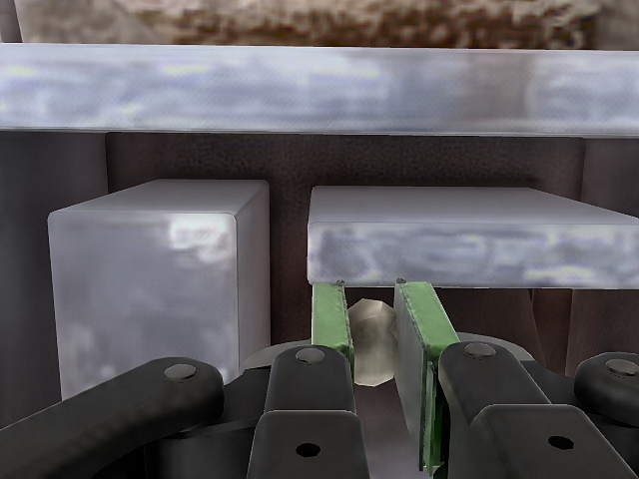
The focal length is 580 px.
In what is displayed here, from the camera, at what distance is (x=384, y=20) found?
25.1cm

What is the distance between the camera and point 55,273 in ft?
0.49

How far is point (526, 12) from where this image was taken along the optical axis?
0.810 feet

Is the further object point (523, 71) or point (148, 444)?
point (523, 71)

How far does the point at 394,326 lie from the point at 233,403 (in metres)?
0.05

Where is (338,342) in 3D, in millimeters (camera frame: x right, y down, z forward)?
(3, 17, 97)

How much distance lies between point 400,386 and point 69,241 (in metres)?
0.09

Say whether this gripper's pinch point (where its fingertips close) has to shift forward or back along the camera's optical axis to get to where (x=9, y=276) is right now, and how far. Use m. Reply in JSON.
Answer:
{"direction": "forward", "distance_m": 0.033}

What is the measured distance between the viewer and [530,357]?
0.10 metres

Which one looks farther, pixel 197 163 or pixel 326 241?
pixel 197 163

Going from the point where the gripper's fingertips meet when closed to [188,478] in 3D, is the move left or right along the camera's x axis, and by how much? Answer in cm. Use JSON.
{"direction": "left", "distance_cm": 2.9}

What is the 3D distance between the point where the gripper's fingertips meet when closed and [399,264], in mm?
23

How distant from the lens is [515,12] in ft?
0.81

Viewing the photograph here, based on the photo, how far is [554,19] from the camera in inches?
9.76

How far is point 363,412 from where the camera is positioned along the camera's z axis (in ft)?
0.69

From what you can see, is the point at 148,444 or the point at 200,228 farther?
the point at 200,228

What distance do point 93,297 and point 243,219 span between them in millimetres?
44

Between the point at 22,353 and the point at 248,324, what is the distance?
0.07m

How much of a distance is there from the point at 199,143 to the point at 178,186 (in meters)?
0.03

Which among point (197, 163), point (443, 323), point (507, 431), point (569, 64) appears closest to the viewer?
point (507, 431)

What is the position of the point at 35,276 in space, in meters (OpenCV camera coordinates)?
(-0.089, 0.012, 0.182)

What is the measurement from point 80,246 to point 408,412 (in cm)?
9.2

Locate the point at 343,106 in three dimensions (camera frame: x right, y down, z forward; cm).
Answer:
(0.6, -3.3, 14.2)

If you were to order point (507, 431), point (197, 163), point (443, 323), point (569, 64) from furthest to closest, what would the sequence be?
1. point (197, 163)
2. point (569, 64)
3. point (443, 323)
4. point (507, 431)

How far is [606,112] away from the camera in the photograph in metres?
0.14

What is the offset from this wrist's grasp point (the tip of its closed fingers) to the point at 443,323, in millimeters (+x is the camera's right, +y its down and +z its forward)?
(11, -5, -28)

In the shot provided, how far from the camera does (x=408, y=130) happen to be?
0.14 metres
